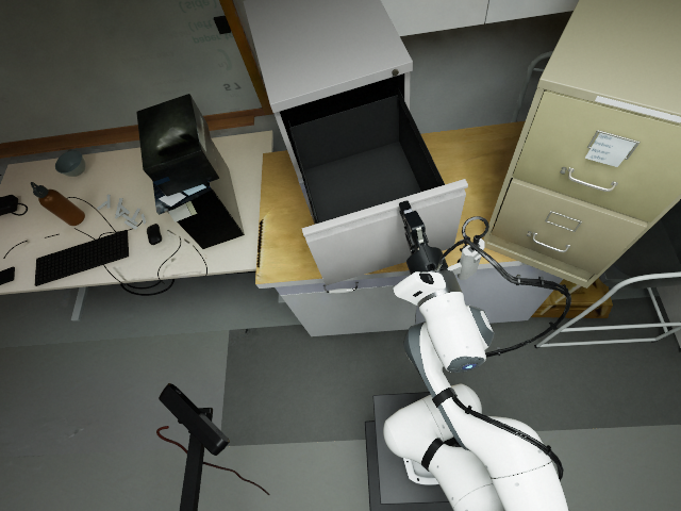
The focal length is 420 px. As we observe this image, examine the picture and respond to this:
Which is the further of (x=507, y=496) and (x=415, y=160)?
(x=415, y=160)

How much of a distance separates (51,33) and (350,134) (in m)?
1.35

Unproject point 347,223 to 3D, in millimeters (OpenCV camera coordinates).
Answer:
(15, -71, 922)

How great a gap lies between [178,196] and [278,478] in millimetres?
1497

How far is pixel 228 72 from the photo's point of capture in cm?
186.4

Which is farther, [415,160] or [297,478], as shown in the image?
[297,478]

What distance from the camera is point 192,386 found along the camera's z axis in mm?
2403

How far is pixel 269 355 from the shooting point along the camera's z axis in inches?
95.38

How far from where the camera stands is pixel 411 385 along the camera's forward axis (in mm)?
2242

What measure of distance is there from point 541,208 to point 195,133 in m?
1.15

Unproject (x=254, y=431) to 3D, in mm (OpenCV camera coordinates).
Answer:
(-459, 944, 2248)

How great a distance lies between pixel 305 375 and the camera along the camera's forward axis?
2.34 m

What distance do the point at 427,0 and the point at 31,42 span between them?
5.153 feet

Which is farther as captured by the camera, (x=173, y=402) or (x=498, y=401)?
(x=498, y=401)

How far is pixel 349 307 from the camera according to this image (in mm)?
1916

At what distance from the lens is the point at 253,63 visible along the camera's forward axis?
1.82 m

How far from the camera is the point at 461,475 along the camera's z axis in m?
0.90
